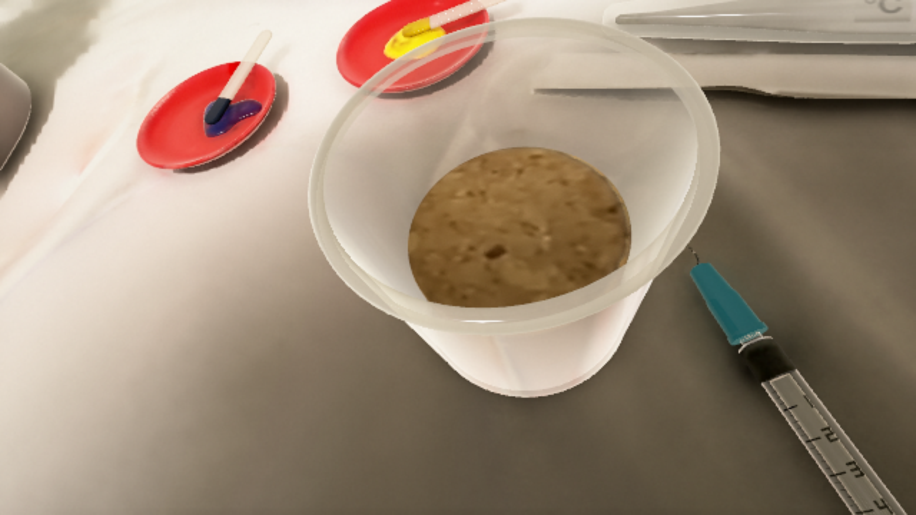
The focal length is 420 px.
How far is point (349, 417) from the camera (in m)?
0.101
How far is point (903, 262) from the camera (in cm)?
9.2
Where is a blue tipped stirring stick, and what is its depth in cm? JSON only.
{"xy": [259, 47], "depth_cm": 17.8}
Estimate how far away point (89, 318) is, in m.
0.135
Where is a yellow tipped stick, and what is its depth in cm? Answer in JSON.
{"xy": [435, 20], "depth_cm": 16.6}
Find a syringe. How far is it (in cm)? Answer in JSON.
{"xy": [846, 481], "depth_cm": 7.1}
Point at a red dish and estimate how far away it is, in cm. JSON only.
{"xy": [162, 140], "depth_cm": 17.2}
